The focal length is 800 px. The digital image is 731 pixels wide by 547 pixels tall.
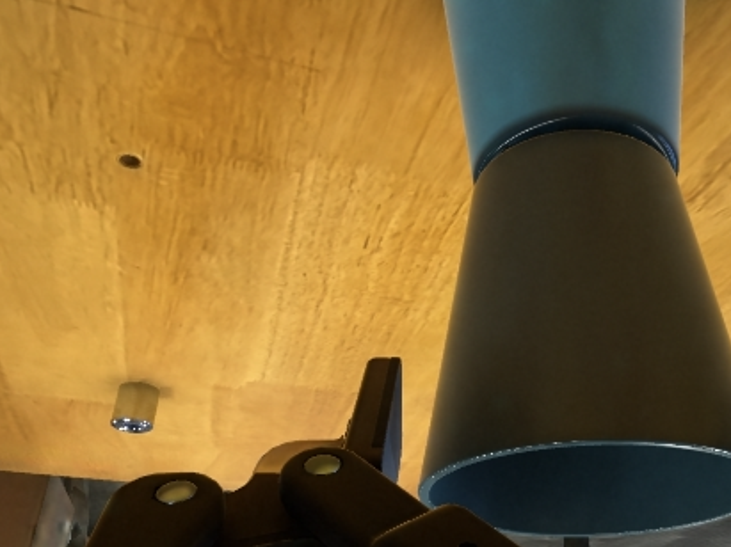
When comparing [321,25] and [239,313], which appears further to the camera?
[239,313]

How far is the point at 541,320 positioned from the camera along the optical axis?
0.158m

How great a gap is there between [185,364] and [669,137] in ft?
1.349

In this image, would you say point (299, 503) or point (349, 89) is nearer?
point (299, 503)

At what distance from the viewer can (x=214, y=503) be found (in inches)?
4.10

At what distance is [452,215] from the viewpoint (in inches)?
14.72

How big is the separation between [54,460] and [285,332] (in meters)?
0.363

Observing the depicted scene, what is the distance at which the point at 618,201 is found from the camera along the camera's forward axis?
17.3cm

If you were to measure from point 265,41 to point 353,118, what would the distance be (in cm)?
4.6

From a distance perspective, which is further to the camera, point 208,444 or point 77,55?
point 208,444

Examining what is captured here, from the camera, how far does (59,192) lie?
385mm

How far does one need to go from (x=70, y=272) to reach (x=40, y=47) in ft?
0.548

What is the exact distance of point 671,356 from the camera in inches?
5.86

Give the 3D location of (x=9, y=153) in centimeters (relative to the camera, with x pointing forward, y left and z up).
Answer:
(36.3, 14.6, 5.0)

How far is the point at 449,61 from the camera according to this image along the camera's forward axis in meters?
0.291

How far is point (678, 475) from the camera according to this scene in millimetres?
192

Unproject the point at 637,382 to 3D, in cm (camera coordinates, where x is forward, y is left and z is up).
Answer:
(14.4, -5.1, -2.0)
